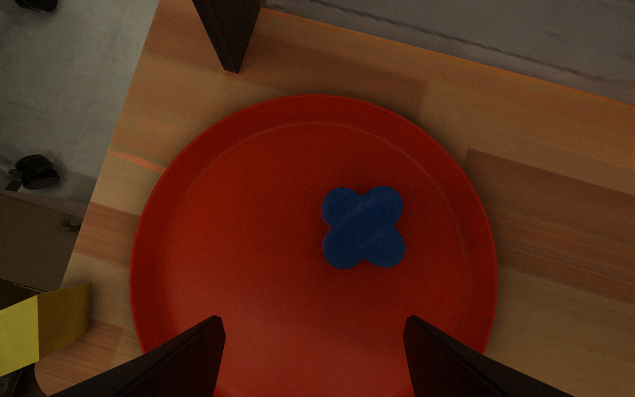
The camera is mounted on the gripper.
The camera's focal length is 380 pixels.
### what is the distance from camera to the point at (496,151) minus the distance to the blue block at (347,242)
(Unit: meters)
0.048 meters

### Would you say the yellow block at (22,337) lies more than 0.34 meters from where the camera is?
no

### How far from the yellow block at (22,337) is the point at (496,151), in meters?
0.252 meters

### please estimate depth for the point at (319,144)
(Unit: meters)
0.211 meters

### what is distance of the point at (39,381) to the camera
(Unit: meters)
0.205 meters

